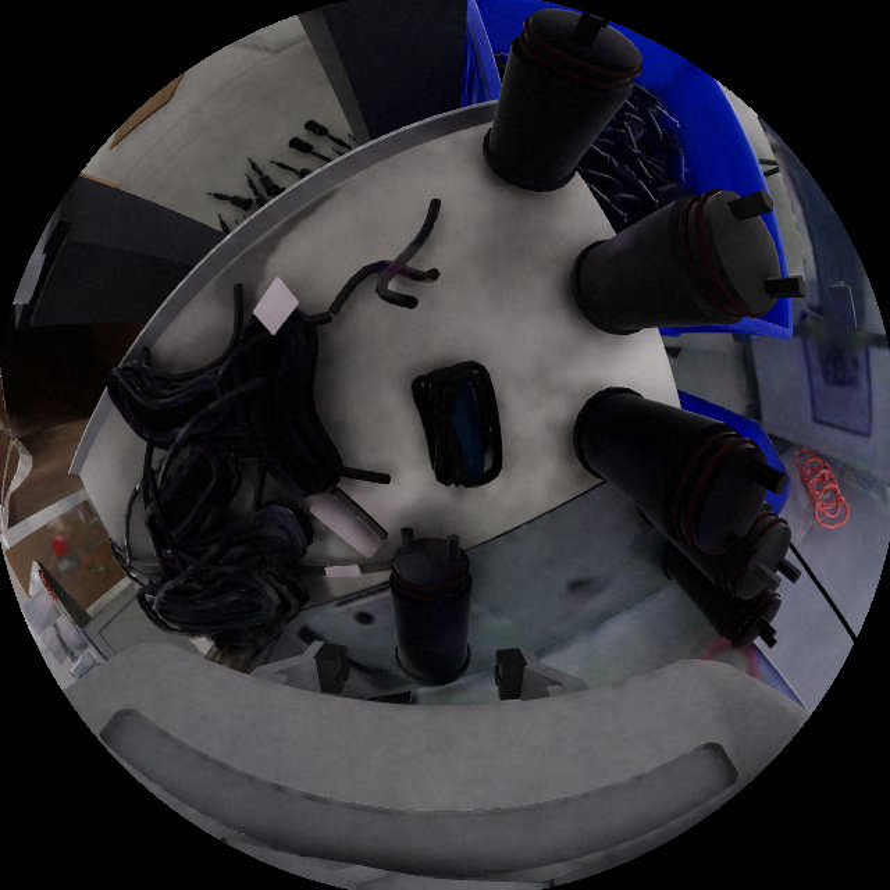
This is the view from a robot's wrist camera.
Compute the distance from the fingertips to the dark cylinder near (426, 604). Answer in meters.
0.027
Estimate the vertical offset, in the gripper frame, from the end-effector axis to the surface at (601, 565). Answer in meters. Count down as positive.
-0.025
Quick one: lateral offset from the jaws to the surface at (694, 598) (meters)? Count left as positive.
-0.153
fingertips to the surface at (601, 565), forward component along the tool axis only (meters)?
0.052
